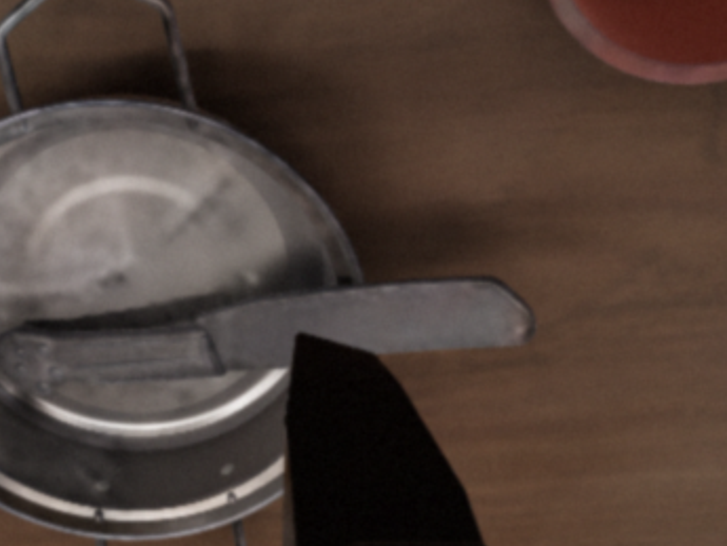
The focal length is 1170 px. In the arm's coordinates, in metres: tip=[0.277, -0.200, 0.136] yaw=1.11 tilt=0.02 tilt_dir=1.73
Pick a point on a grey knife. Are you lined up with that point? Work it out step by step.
Grey knife: pixel (188, 355)
Going straight down, the gripper lands at: (168, 113)
Error right in the image ~ 0.002 m
Error up in the image ~ -0.053 m
Image right, in the arm's axes = (cos(yaw), sin(yaw)) = (cos(1.11), sin(1.11)) = (0.445, 0.896)
Image up, in the arm's axes = (-sin(yaw), cos(yaw)) = (-0.896, 0.445)
Move = error right * image right + error up * image up = 0.002 * (0.445, 0.896) + (-0.053) * (-0.896, 0.445) = (0.048, -0.022) m
Goal = tip + move = (0.277, -0.200) + (0.048, -0.022) = (0.325, -0.222) m
Distance to move = sqrt(0.048**2 + (-0.022)**2) = 0.053 m
Lined up (within 0.02 m)? 0.053 >= 0.02, so no
